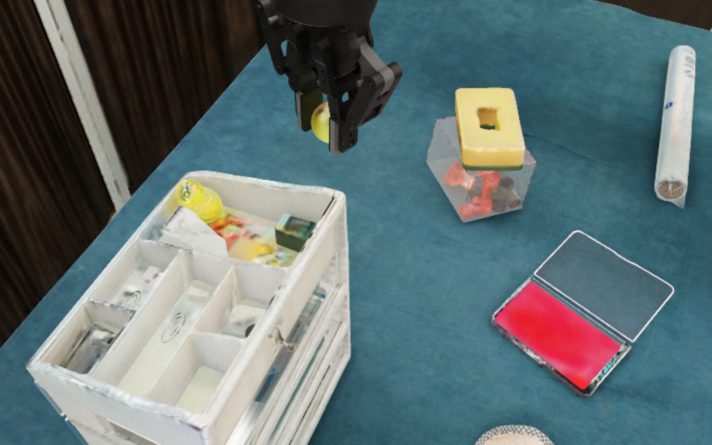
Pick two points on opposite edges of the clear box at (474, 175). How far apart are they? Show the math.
Real span ≈ 13.6 cm
Edge pixels: (427, 155), (524, 198)
Apparent span = √((524 - 427)² + (198 - 155)²) = 106 px
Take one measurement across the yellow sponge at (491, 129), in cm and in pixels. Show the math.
Real span ≈ 7.2 cm
Edge pixels: (457, 129), (520, 129)
Apparent span = 520 - 457 = 63 px
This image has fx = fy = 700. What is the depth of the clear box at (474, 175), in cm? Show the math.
Depth = focal length × real span / apparent span = 700 × 13.6 / 106 = 89.8 cm
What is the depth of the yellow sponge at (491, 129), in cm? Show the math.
Depth = focal length × real span / apparent span = 700 × 7.2 / 63 = 80.0 cm
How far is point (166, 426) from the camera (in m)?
0.444
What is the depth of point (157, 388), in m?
0.460
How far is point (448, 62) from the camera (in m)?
1.064
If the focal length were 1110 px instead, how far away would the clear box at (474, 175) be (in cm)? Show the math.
Depth = focal length × real span / apparent span = 1110 × 13.6 / 106 = 142.4 cm
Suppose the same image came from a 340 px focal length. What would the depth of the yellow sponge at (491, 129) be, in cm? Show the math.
Depth = focal length × real span / apparent span = 340 × 7.2 / 63 = 38.9 cm
